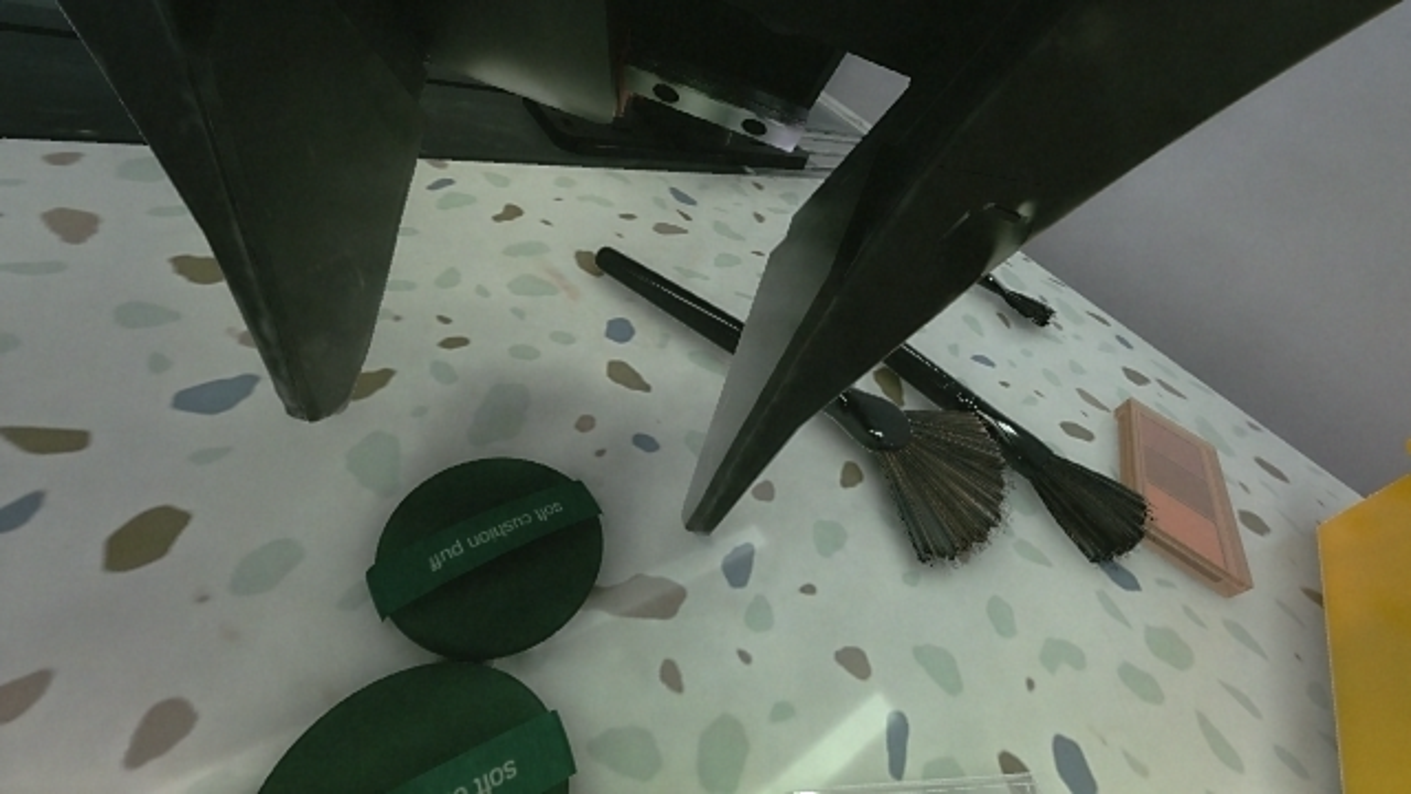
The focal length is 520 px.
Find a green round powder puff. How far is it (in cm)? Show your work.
Location: (510, 592)
Edges: (390, 515), (586, 601)
Size in pixels = √((586 - 390)² + (601 - 515)²) = 214 px
True size ≈ 5.2 cm
Depth = focal length × true size / size in pixels = 520 × 5.2 / 214 = 12.6 cm
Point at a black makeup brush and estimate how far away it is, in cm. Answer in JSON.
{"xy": [1063, 486], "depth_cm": 20.6}
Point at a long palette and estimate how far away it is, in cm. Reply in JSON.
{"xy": [1171, 488], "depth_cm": 23.1}
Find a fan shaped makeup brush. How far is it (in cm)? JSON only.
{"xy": [927, 477], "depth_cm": 18.8}
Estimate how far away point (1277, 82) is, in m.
0.33
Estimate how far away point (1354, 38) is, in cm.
30.3
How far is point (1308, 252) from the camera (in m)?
0.33
